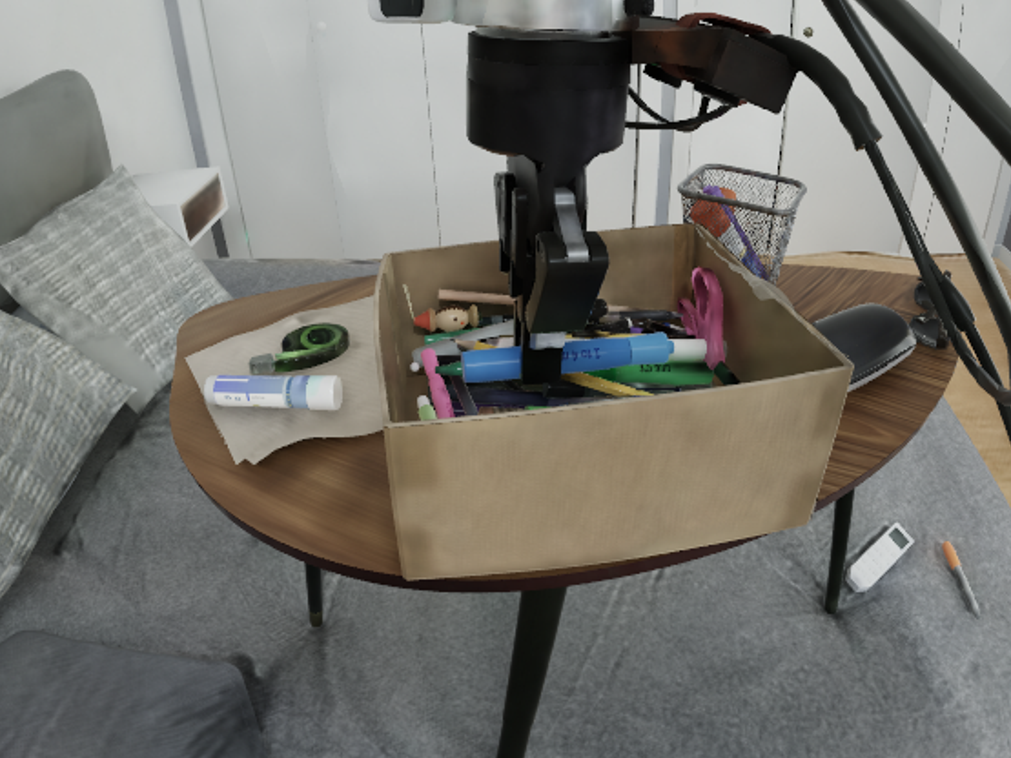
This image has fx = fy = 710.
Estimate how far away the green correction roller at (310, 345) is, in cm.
58.9
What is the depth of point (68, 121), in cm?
142.9
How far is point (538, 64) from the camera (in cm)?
27.2
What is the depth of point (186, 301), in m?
1.36
